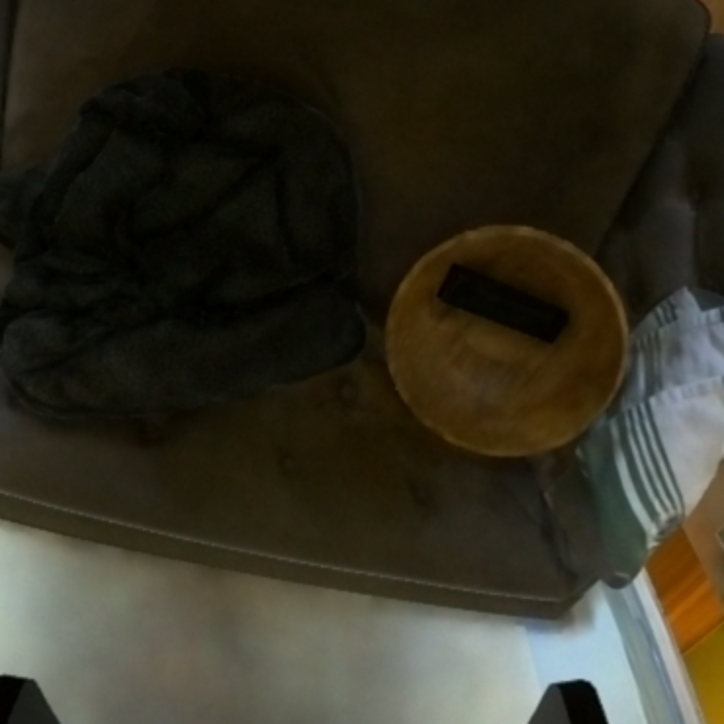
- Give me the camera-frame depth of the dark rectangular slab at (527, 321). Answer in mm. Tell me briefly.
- 690mm or so.
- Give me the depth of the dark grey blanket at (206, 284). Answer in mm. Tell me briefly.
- 545mm or so.
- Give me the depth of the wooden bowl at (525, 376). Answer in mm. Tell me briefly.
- 734mm or so.
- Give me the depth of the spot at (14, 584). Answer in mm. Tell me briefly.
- 524mm or so.
